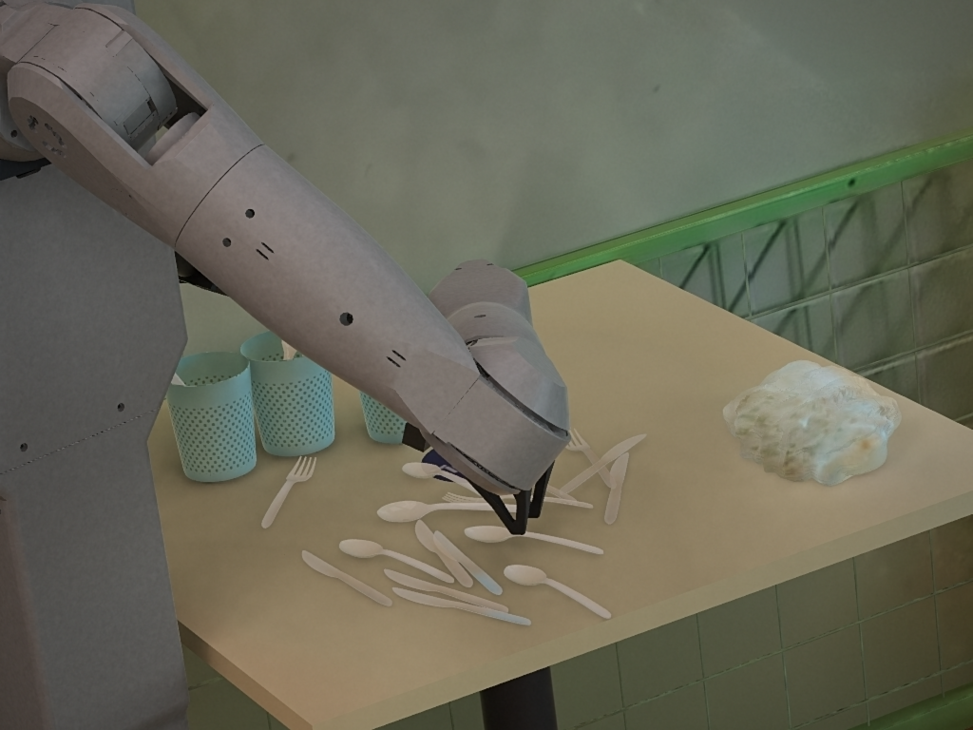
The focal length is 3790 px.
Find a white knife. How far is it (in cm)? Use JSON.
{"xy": [617, 466], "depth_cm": 375.2}
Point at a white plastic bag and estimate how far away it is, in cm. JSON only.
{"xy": [785, 409], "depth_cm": 371.1}
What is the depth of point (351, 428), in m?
3.928
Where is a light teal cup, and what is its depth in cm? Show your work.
Pixel: (218, 402)
Endpoints: (205, 352), (215, 481)
Apparent span = sqrt((215 - 205)^2 + (481 - 352)^2) = 129 px
Actual span ≈ 13.7 cm
Depth = focal length * actual span / apparent span = 3790 * 13.7 / 129 = 402.5 cm
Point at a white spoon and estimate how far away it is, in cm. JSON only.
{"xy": [522, 578], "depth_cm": 353.3}
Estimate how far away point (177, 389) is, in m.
3.795
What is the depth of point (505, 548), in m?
3.605
